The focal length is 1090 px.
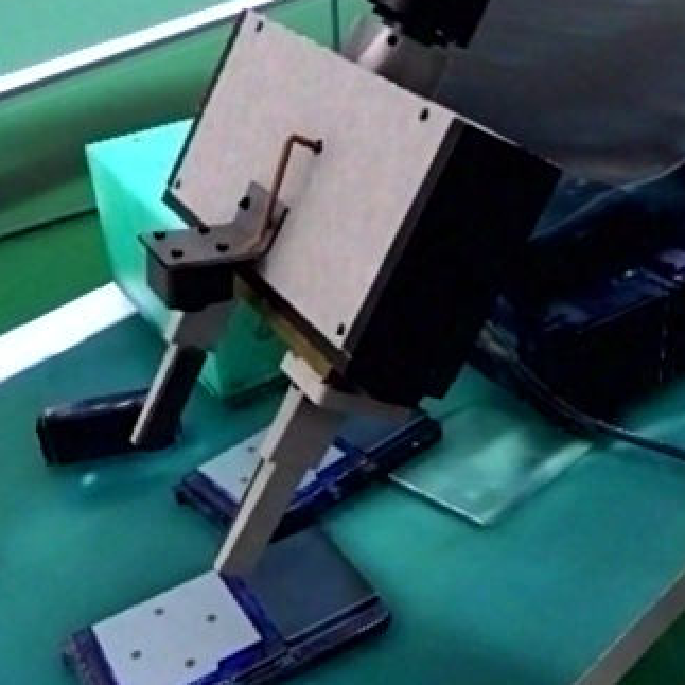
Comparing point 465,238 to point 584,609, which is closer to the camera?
point 465,238

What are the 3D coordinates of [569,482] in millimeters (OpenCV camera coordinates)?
(108, 67, 515)

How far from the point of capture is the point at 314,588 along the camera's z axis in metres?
0.456

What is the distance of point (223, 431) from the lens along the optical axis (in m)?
0.574

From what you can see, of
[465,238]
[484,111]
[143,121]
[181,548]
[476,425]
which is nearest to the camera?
[465,238]

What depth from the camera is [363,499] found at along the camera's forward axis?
1.704 ft

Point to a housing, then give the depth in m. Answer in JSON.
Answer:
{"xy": [306, 582], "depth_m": 0.459}

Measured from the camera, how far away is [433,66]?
0.362 meters

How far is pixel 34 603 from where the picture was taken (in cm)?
48.4

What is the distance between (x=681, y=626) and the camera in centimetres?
140.5

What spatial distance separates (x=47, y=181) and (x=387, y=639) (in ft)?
1.870

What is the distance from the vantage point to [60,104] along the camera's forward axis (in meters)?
1.037

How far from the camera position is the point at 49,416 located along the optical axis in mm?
548

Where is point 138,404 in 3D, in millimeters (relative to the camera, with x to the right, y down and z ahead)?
(-102, 31, 550)

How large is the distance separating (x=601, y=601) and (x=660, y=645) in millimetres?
1018

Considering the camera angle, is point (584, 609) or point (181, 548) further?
point (181, 548)

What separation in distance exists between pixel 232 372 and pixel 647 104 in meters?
0.297

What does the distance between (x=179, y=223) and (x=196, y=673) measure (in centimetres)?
23.4
